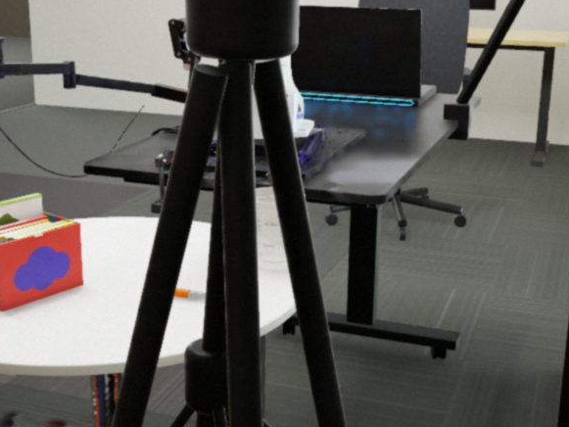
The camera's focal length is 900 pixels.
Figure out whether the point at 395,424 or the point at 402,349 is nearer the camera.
the point at 395,424
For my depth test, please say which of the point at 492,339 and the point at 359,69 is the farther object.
the point at 492,339
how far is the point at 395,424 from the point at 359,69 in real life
0.96m
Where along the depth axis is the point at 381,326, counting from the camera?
2.78m
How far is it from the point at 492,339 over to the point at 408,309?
0.34m
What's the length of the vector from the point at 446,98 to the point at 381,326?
0.72m
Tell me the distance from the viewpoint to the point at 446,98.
2.59m
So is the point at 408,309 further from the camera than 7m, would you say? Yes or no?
no
